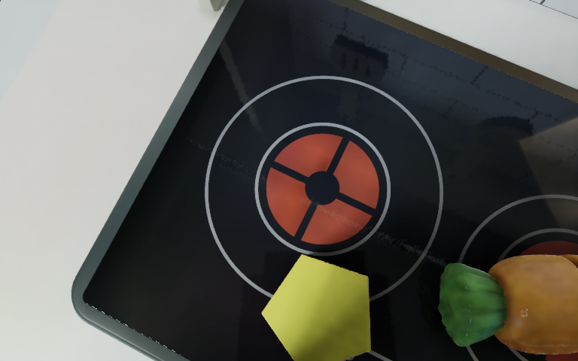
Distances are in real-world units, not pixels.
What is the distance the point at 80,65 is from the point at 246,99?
0.087 meters

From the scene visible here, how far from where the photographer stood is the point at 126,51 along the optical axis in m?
0.233

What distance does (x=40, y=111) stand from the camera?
0.229 metres

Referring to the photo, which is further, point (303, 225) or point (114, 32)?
point (114, 32)

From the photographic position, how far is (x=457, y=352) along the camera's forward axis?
195mm

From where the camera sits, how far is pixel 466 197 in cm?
20.7

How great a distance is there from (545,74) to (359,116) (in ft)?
0.296

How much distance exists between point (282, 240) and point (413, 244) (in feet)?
0.189

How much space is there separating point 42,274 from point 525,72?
242mm

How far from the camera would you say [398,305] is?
0.656ft

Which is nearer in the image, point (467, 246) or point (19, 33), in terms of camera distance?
point (467, 246)

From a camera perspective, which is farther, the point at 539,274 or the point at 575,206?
the point at 575,206

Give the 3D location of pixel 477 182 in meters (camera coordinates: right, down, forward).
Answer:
(0.084, 0.001, 0.208)

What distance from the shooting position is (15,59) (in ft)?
0.771

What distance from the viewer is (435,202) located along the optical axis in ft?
0.679

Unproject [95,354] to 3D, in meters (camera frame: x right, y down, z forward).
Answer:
(-0.086, 0.077, 0.207)

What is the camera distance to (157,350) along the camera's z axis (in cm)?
20.2
